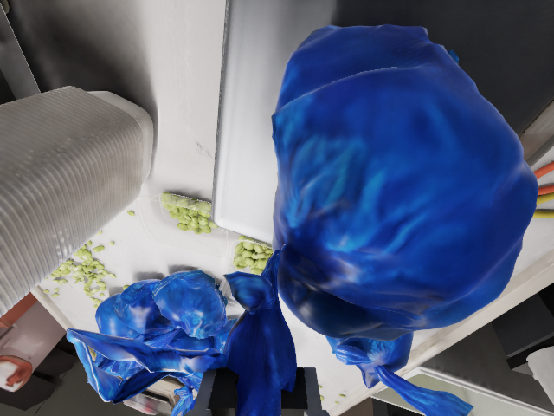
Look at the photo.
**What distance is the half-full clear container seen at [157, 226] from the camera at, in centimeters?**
48.7 cm or so.

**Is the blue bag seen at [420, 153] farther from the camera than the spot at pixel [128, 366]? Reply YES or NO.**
NO.

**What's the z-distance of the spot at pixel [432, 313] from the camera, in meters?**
Estimated at 0.102 m.

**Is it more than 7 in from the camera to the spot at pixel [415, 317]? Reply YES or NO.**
NO.

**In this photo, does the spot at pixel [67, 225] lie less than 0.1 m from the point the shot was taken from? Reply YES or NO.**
NO.

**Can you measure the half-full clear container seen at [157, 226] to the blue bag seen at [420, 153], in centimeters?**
Around 50.1 cm, point to point.

